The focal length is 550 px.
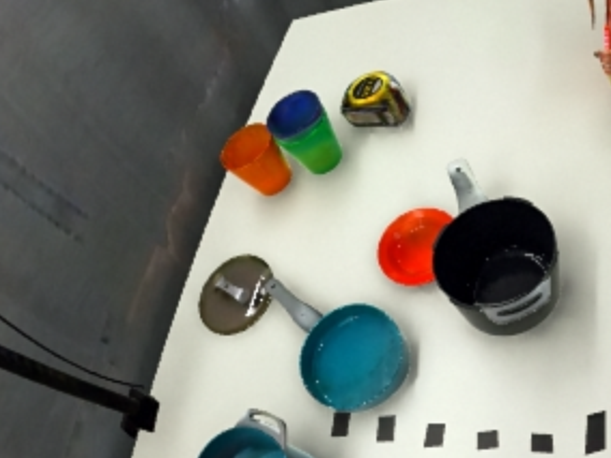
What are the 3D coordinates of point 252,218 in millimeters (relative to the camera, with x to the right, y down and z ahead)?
(-73, -14, 755)

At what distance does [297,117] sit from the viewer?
28.52 inches

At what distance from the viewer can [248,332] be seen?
0.654 m

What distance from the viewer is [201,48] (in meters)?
1.214

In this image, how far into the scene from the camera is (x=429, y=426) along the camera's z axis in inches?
19.21

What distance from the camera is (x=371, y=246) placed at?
0.633 meters

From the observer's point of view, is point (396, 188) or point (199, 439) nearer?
point (199, 439)

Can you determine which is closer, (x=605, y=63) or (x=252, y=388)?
(x=605, y=63)

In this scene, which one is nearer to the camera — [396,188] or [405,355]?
[405,355]

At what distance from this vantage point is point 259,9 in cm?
141.4

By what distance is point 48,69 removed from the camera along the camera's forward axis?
0.866 metres

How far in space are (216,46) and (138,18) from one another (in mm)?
256

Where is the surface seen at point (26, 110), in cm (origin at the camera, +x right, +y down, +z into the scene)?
(-47.7, -18.4, 83.1)

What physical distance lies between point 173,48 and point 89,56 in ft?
0.794

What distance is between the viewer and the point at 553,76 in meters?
0.629

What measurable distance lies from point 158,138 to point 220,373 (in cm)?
61.9

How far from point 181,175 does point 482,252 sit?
77.9 cm
